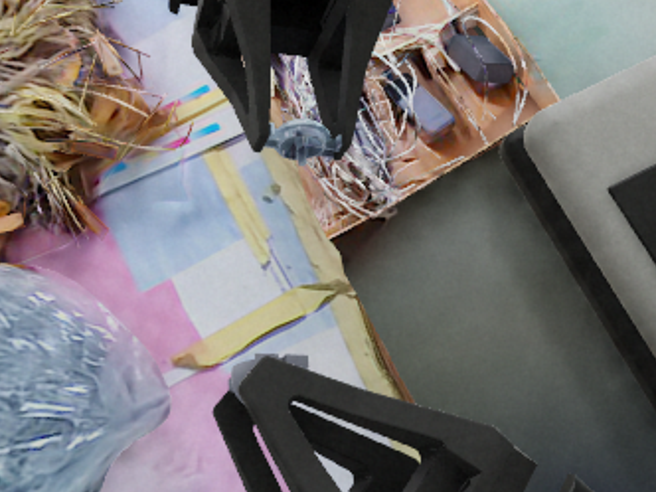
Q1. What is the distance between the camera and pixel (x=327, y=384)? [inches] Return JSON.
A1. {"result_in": 8.9}

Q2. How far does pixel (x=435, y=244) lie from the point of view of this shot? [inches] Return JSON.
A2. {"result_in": 44.3}

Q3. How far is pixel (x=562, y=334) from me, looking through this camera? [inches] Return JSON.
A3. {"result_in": 43.2}

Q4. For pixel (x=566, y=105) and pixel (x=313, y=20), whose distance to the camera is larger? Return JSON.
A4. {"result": "pixel (x=566, y=105)"}

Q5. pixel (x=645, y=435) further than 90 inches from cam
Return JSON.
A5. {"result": false}

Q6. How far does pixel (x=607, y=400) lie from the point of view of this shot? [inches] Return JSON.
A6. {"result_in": 42.5}

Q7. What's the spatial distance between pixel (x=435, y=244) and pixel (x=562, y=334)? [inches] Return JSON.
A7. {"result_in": 8.9}

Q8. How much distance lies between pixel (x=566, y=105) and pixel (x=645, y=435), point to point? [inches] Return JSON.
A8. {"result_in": 19.2}

